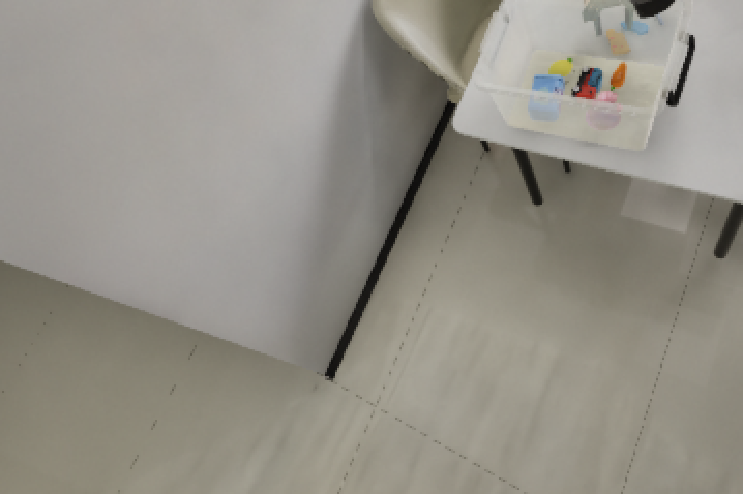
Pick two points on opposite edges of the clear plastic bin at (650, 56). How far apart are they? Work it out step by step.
True size ~ 42.7 cm
Opposite edges: (484, 39), (686, 78)
Size in the image = sqrt((686 - 484)**2 + (78 - 39)**2) = 206 px
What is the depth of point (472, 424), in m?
1.942
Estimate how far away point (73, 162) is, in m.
1.077
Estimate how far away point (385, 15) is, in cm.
168.4
